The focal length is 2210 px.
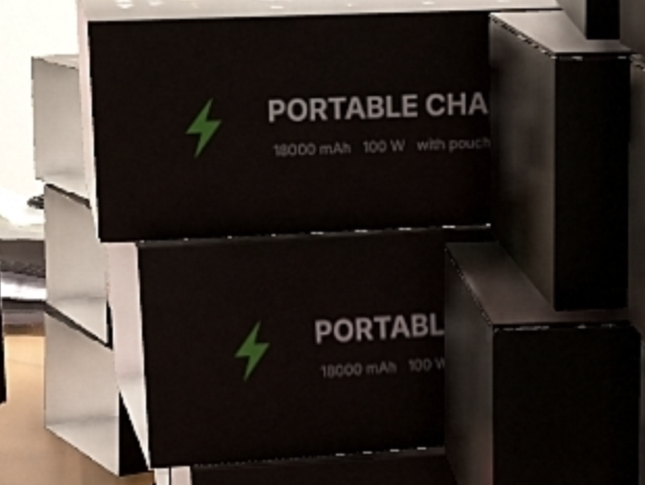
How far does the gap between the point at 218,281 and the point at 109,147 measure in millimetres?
47

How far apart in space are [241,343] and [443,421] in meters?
0.062

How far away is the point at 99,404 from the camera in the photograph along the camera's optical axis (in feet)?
3.667

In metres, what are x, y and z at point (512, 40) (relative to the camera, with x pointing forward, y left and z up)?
(0.562, -0.048, 0.051)

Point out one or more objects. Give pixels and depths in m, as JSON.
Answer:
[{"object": "black printed box", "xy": [249, 124], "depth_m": 0.610}]

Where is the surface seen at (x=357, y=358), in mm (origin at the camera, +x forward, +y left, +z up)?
(616, -10, -32)

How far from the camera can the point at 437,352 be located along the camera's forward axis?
620 mm

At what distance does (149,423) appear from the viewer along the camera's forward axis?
1.991ft

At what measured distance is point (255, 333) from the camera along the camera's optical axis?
2.003 ft

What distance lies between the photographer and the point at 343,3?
2.067ft

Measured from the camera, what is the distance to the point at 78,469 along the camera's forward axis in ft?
3.404

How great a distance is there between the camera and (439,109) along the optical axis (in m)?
0.616

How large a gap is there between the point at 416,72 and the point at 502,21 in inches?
1.69

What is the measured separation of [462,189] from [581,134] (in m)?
0.115

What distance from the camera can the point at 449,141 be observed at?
61.8cm
